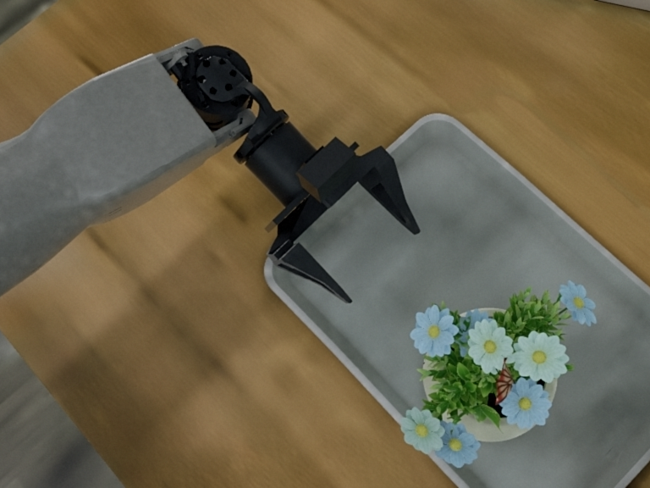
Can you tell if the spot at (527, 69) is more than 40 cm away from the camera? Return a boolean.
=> True
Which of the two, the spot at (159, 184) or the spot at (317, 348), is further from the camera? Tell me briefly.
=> My answer is the spot at (317, 348).
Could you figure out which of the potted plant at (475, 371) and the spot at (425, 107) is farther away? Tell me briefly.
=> It would be the spot at (425, 107).
